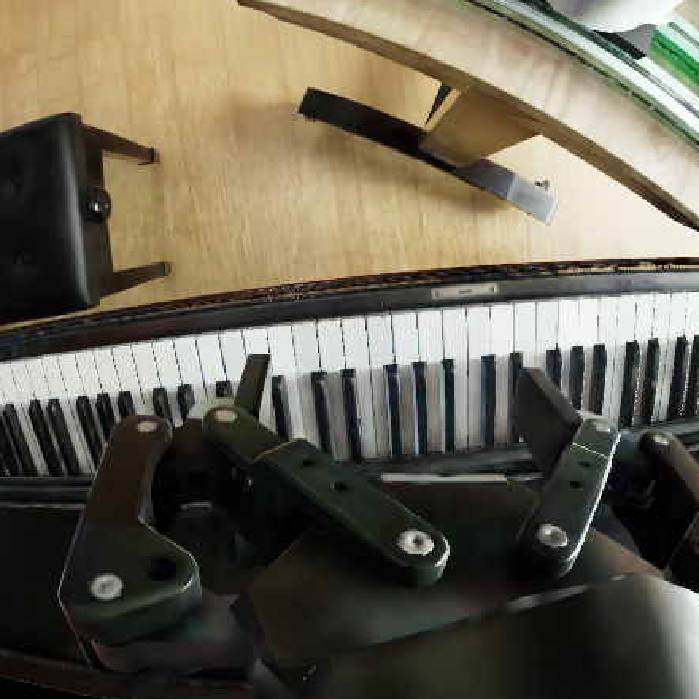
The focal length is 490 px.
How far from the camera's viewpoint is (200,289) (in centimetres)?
119.9

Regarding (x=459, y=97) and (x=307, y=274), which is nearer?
(x=459, y=97)

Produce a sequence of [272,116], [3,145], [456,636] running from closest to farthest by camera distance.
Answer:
[456,636] → [3,145] → [272,116]

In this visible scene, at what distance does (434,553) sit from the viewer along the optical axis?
0.07 metres

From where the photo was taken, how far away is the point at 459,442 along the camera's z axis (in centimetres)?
49.3

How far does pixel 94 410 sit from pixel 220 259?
760mm

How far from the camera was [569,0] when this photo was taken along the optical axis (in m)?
0.32

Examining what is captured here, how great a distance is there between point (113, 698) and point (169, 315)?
1.207 ft

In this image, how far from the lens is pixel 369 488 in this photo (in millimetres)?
87

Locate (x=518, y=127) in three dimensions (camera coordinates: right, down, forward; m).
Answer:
(0.208, -0.268, 0.531)

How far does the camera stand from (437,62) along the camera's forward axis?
1.331 feet

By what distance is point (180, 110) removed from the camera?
108.6 centimetres

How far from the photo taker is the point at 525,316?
45.5 centimetres

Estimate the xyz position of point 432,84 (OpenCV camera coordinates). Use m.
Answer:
(0.215, -0.649, 1.080)

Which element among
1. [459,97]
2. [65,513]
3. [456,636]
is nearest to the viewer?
[456,636]

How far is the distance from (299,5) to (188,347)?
35.2 cm

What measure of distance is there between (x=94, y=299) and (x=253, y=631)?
0.81 m

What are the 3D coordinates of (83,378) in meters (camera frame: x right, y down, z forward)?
(-0.283, 0.029, 0.470)

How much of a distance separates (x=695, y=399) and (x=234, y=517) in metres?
0.56

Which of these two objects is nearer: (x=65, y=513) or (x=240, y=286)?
(x=65, y=513)

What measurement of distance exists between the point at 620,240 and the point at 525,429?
1259 millimetres

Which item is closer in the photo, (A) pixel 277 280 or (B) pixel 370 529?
(B) pixel 370 529

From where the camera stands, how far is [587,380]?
18.68 inches
